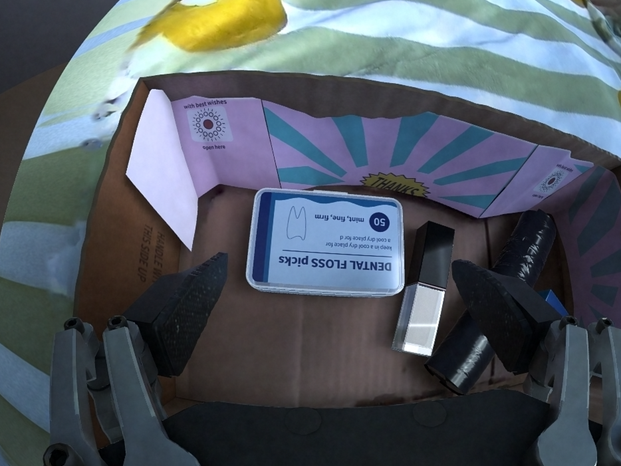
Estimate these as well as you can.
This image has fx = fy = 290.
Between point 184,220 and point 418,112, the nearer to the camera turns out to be point 418,112.
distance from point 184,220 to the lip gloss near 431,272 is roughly fifteen centimetres
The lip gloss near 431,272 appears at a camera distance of seventeen centimetres.
